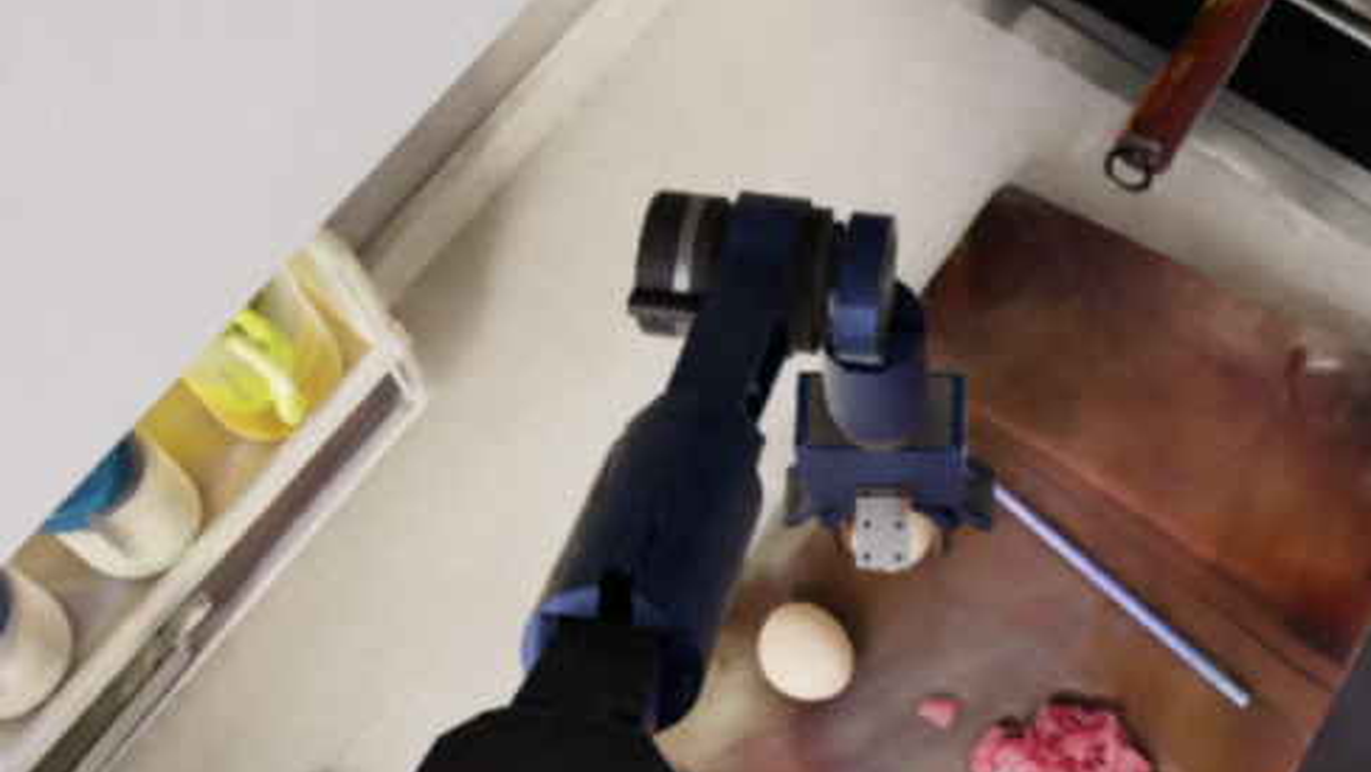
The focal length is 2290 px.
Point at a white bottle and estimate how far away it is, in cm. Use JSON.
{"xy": [150, 531], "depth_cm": 116.3}
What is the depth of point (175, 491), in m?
1.18
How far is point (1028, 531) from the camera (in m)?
1.29
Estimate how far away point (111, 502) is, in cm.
112.2
